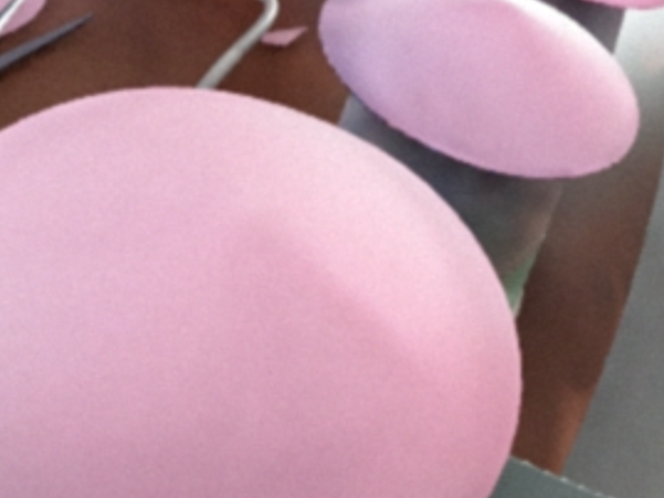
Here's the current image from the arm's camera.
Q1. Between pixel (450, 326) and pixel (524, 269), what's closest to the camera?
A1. pixel (450, 326)

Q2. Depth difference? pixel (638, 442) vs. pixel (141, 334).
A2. 96.7 centimetres

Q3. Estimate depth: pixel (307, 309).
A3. 6.5 centimetres

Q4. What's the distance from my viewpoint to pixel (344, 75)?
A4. 13.0 centimetres

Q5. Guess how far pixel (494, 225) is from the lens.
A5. 14.4 centimetres

